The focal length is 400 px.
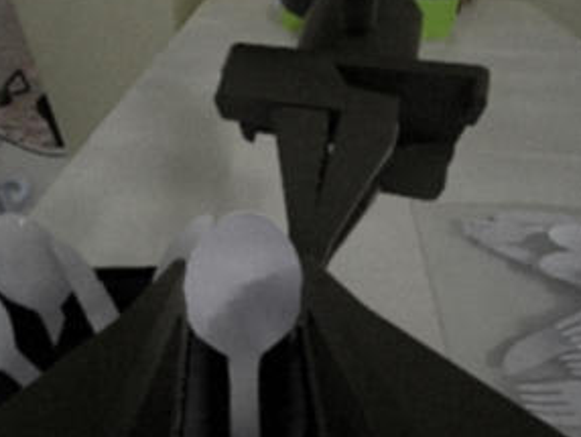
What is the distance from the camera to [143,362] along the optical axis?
0.224 ft

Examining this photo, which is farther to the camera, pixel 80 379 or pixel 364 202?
pixel 364 202

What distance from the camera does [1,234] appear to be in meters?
0.148

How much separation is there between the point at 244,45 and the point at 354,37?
45mm

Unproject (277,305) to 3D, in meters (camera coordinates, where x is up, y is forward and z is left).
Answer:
(-0.025, 0.124, 0.005)

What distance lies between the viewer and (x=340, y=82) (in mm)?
157

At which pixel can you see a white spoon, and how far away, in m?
(238, 320), 0.126 m

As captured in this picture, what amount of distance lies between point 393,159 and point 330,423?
12.6cm

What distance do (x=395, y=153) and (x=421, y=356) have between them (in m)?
0.138

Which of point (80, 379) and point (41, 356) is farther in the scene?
point (41, 356)

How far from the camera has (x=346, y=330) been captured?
0.250ft

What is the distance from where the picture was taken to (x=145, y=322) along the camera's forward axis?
0.247 feet

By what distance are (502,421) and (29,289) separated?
6.70 inches

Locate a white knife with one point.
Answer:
[98, 299]

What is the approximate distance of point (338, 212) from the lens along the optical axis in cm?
14.8

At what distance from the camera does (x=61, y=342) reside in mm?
155

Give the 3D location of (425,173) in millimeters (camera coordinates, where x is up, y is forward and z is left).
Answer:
(22, 190, -58)

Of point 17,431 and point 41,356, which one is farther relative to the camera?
point 41,356

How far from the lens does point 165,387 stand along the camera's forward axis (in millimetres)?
96
